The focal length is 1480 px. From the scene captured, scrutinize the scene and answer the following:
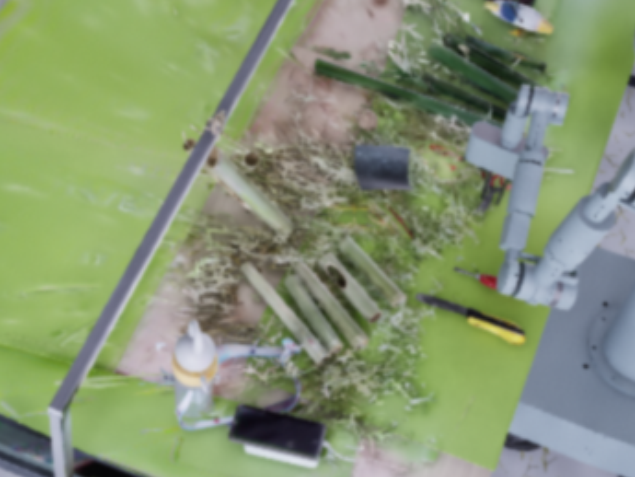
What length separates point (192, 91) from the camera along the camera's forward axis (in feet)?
10.657

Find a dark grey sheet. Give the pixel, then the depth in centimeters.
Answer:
(376, 170), 314.9 centimeters

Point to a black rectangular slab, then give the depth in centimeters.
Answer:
(308, 431), 274.3 centimeters

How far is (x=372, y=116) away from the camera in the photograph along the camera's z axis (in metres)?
3.220

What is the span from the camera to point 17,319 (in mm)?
2862

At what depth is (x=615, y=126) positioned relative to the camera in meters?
4.348

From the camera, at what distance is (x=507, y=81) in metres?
3.354

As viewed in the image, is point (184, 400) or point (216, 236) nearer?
point (184, 400)

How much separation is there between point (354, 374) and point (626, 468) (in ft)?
2.867

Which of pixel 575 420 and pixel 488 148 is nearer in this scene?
pixel 488 148

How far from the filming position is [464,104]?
10.850 ft

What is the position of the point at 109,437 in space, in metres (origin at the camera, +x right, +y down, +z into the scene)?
(-0.385, 0.368, 2.732)

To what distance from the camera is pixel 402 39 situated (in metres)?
3.394

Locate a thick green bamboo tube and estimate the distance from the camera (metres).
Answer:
(470, 72), 3.326 metres

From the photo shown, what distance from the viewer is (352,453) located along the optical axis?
2.766 m

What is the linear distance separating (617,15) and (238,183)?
3.741ft

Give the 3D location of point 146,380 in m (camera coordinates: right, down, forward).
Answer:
(-0.326, 0.270, 2.816)

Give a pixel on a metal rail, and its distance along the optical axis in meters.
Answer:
[120,297], 2.588 meters

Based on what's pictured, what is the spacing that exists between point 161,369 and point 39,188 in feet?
1.710

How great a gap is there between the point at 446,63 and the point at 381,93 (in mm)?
180

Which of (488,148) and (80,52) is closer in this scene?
(488,148)
